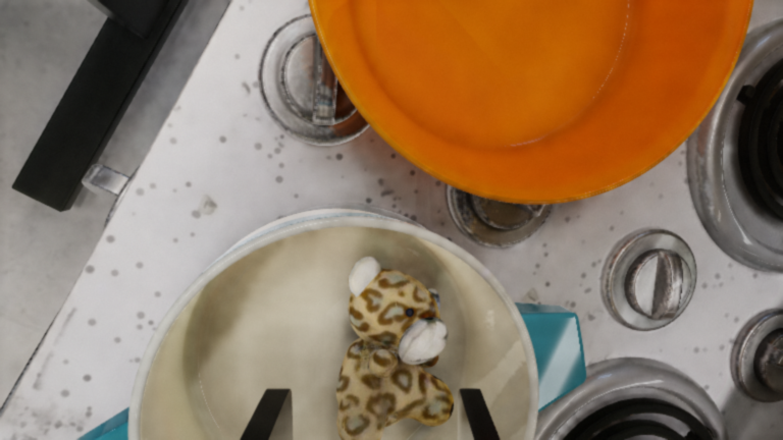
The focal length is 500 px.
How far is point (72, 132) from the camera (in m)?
0.642
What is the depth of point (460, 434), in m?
0.142
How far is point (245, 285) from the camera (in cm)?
19.4
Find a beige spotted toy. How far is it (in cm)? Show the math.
Position in the image: (403, 325)
Edges: (395, 270), (395, 423)
Span in the image = 423 − 270 = 153 px
Physical span ≈ 5.7 cm
Distance = focal length × physical span ÷ span in the image = 500 × 5.7 ÷ 153 = 18.6 cm
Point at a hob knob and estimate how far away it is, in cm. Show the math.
Position in the image: (661, 273)
Edges: (642, 314), (673, 251)
Span in the image = √((673 − 642)² + (314 − 251)²) = 70 px
Physical span ≈ 3.5 cm
Distance = focal length × physical span ÷ span in the image = 500 × 3.5 ÷ 70 = 25.0 cm
